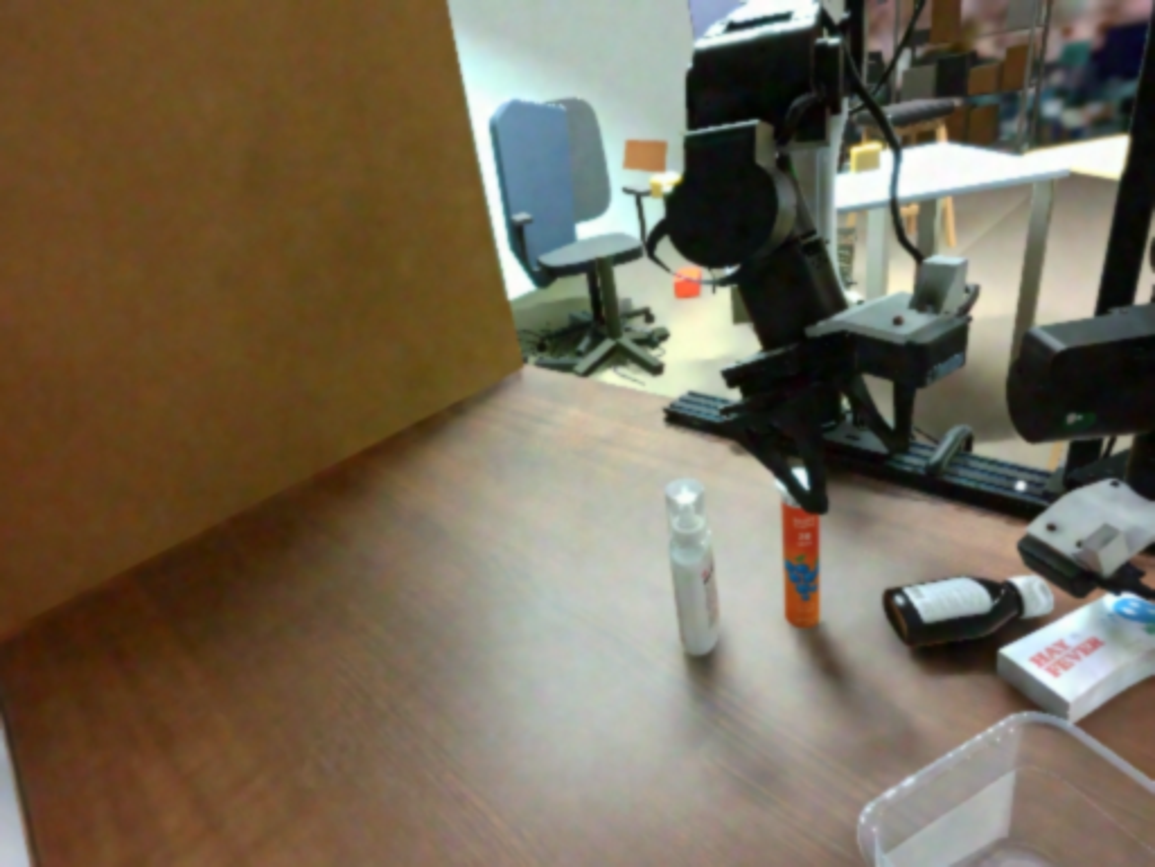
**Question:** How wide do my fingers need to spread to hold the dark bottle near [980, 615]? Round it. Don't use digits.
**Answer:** Five centimetres.

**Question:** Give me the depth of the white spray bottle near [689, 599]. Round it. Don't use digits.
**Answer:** Fifty centimetres.

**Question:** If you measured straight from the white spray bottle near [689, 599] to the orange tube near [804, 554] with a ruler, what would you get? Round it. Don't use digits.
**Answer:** Nine centimetres.

